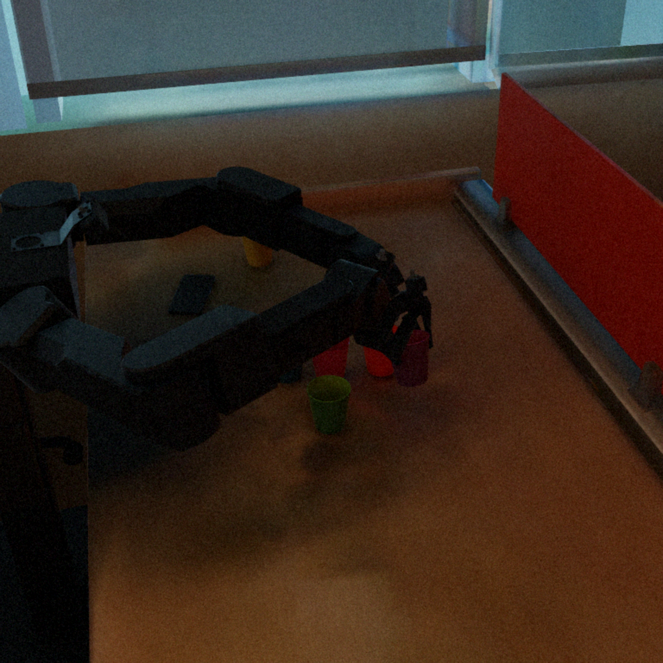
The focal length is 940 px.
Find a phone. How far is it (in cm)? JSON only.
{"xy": [191, 287], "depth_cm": 206.4}
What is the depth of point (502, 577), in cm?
136.6
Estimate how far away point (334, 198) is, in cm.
235.1
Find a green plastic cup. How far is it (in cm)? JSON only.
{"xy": [337, 397], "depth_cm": 166.6}
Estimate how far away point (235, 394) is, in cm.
110.6
